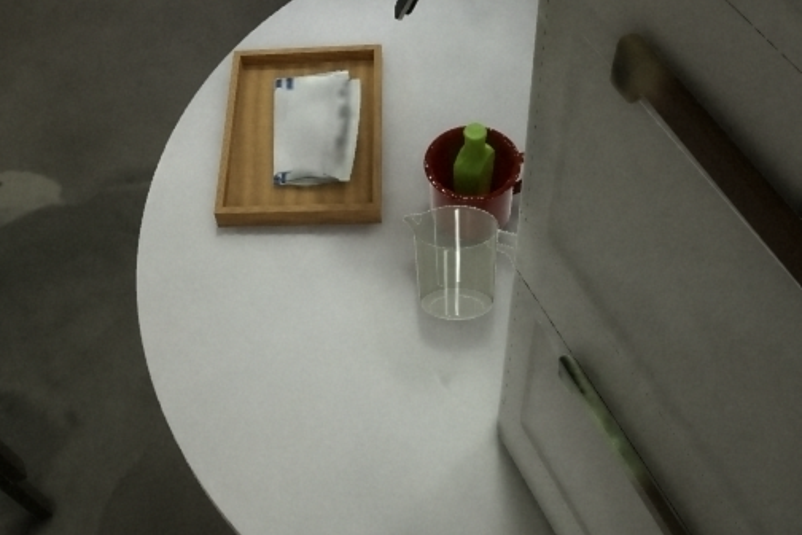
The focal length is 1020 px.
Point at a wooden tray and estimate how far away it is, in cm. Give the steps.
Pixel: (319, 53)
Edges: (240, 58), (373, 52)
Size in the image = √((373 - 240)² + (58 - 52)²) = 133 px
Real size ≈ 15.3 cm
Distance from the camera = focal length · real size / size in the image = 1020 · 15.3 / 133 = 117.3 cm
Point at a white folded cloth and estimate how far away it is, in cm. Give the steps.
Pixel: (328, 142)
Edges: (273, 128), (358, 128)
Size in the image = 358 - 273 = 85 px
Real size ≈ 9.3 cm
Distance from the camera = focal length · real size / size in the image = 1020 · 9.3 / 85 = 111.6 cm
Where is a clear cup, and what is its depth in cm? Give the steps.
Pixel: (460, 265)
Edges: (455, 205), (477, 316)
Size in the image = √((477 - 455)² + (316 - 205)²) = 113 px
Real size ≈ 10.5 cm
Distance from the camera = focal length · real size / size in the image = 1020 · 10.5 / 113 = 94.8 cm
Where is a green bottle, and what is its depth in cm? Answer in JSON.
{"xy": [473, 160], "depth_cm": 95.7}
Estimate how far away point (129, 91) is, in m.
2.231
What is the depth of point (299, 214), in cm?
103.6
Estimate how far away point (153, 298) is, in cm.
102.1
